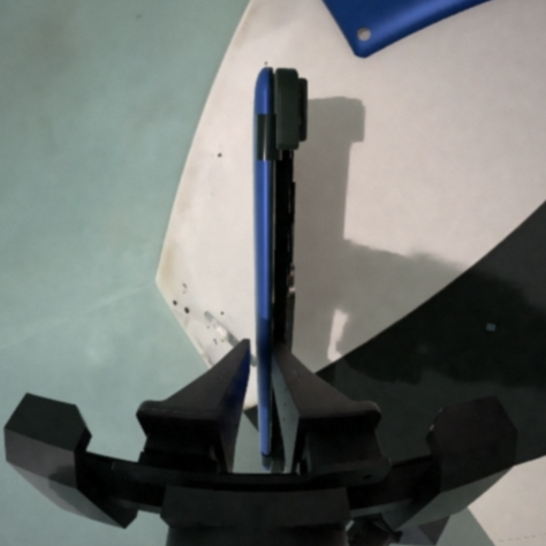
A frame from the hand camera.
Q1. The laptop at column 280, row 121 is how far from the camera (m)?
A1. Depth: 0.091 m.

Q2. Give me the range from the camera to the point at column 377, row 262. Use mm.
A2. 223 mm or so.

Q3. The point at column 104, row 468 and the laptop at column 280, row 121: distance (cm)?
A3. Around 14.0 cm.

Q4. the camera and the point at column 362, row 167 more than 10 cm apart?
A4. Yes

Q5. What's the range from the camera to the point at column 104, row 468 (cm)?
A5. It's about 8.2 cm away.

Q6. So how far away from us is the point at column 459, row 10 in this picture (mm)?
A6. Close to 109 mm.

